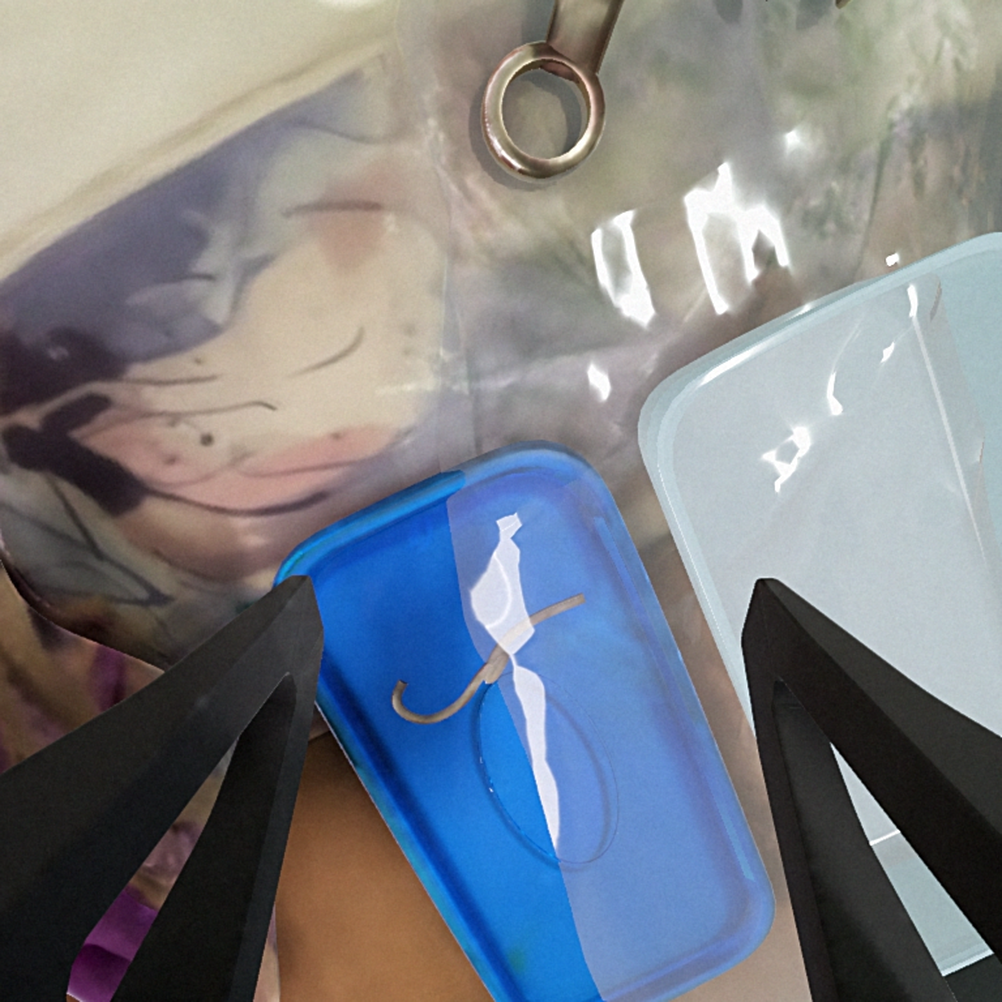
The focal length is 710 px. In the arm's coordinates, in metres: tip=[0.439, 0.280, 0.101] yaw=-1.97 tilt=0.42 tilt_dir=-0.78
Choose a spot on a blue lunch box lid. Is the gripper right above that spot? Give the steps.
Blue lunch box lid: at (512, 923)
Where the gripper would land: (476, 481)
Error right in the image ≈ 0.011 m
Error up in the image ≈ -0.154 m
Image right, in the arm's axes = (cos(yaw), sin(yaw)) = (cos(-1.97), sin(-1.97)) = (-0.389, -0.921)
Image up, in the arm's axes = (-sin(yaw), cos(yaw)) = (0.921, -0.389)
Move = error right * image right + error up * image up = 0.011 * (-0.389, -0.921) + (-0.154) * (0.921, -0.389) = (-0.146, 0.050) m
New position = tip + move = (0.439, 0.280) + (-0.146, 0.050) = (0.293, 0.330) m
Distance to move = sqrt((-0.146)^2 + 0.050^2) = 0.154 m
Lined up (within 0.02 m)? 0.154 >= 0.02, so no
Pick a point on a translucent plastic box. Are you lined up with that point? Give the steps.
Translucent plastic box: at (966, 303)
Where the gripper would land: (476, 481)
Error right in the image ≈ 0.128 m
Error up in the image ≈ 0.046 m
Image right, in the arm's axes = (cos(yaw), sin(yaw)) = (cos(-1.97), sin(-1.97)) = (-0.389, -0.921)
Image up, in the arm's axes = (-sin(yaw), cos(yaw)) = (0.921, -0.389)
Move = error right * image right + error up * image up = 0.128 * (-0.389, -0.921) + 0.046 * (0.921, -0.389) = (-0.007, -0.136) m
New position = tip + move = (0.439, 0.280) + (-0.007, -0.136) = (0.432, 0.144) m
Distance to move = sqrt((-0.007)^2 + (-0.136)^2) = 0.136 m
Lined up (within 0.02 m)? 0.136 >= 0.02, so no
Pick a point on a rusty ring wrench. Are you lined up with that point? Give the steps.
Rusty ring wrench: at (573, 24)
Where the gripper would land: (476, 481)
Error right in the image ≈ 0.023 m
Error up in the image ≈ 0.107 m
Image right, in the arm's axes = (cos(yaw), sin(yaw)) = (cos(-1.97), sin(-1.97)) = (-0.389, -0.921)
Image up, in the arm's axes = (-sin(yaw), cos(yaw)) = (0.921, -0.389)
Move = error right * image right + error up * image up = 0.023 * (-0.389, -0.921) + 0.107 * (0.921, -0.389) = (0.090, -0.063) m
New position = tip + move = (0.439, 0.280) + (0.090, -0.063) = (0.529, 0.217) m
Distance to move = sqrt(0.090^2 + (-0.063)^2) = 0.110 m
Lined up (within 0.02 m)? 0.110 >= 0.02, so no
